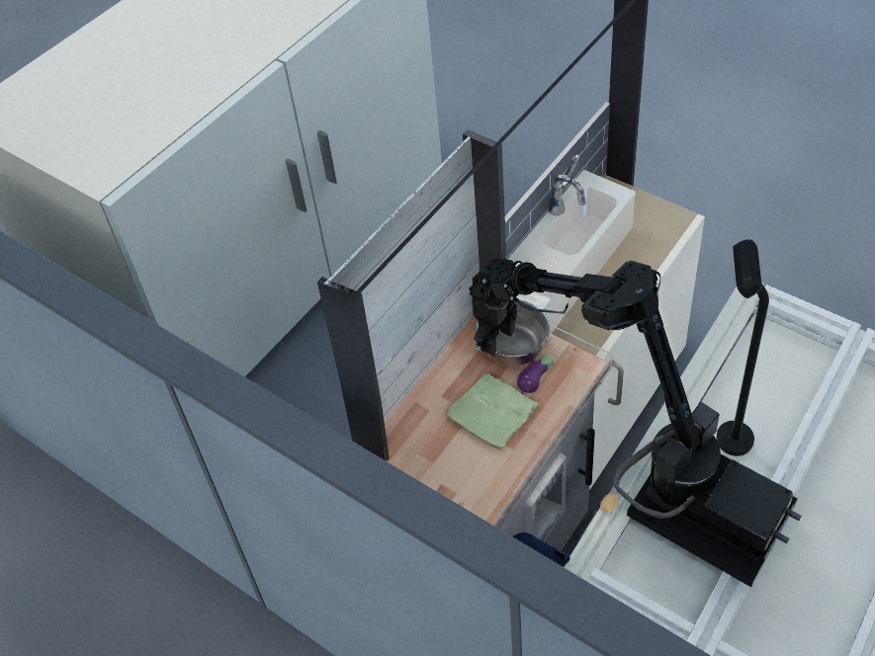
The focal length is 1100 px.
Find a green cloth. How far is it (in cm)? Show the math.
Location: (490, 419)
Edges: (465, 392), (519, 427)
Apparent size = √((519 - 465)² + (427 - 392)²) = 64 px
Actual size ≈ 10.7 cm
Distance = focal length × actual size / apparent size = 1100 × 10.7 / 64 = 183.9 cm
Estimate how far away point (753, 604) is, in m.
1.569
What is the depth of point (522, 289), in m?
1.563
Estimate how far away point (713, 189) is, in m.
2.806
